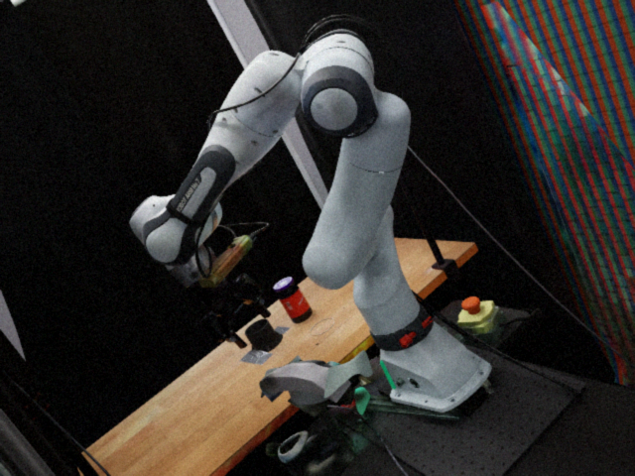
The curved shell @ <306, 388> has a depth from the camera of 1.15m.
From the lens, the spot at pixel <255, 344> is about 1.81m away.
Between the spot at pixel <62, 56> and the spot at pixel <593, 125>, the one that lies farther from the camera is the spot at pixel <62, 56>.
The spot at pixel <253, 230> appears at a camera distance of 2.36m.
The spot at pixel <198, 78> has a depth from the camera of 2.22m.
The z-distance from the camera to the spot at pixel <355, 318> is 1.72m.
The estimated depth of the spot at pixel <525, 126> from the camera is 1.74m.
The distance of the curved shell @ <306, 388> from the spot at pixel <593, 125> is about 1.01m.
